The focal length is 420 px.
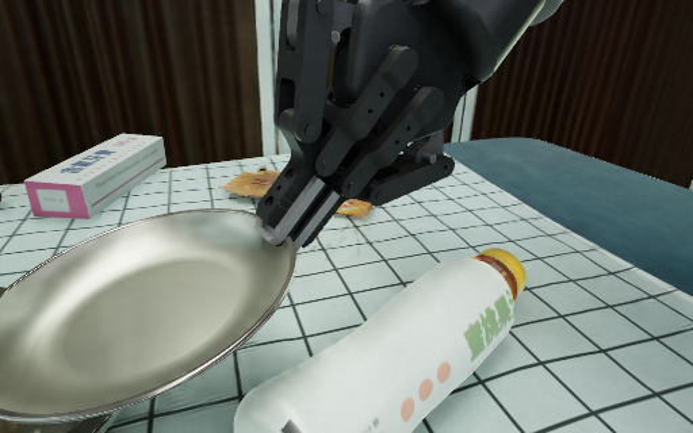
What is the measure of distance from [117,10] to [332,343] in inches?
21.65

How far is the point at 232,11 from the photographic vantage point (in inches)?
23.43

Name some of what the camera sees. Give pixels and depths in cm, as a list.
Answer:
- plate (91, 310): 18.8 cm
- white bottle (479, 303): 23.3 cm

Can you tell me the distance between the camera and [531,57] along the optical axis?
869 millimetres

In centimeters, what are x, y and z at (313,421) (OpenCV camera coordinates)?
(-1.2, 7.5, 15.4)

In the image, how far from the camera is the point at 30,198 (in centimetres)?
42.2

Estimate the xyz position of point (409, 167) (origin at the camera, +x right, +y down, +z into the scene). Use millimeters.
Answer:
(34, -27, 228)

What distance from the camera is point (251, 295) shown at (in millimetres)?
184

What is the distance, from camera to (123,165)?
1.596 ft

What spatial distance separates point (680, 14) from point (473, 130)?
49.0 cm

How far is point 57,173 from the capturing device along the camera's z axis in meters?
0.436

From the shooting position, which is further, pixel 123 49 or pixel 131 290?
pixel 123 49

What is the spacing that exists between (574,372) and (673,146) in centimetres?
102.5

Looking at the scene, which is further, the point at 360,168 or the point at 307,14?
the point at 360,168

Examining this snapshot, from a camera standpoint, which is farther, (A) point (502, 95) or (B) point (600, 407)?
(A) point (502, 95)

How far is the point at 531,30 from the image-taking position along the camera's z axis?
84.6cm

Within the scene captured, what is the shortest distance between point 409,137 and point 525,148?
1.989ft

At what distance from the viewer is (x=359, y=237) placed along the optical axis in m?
0.413
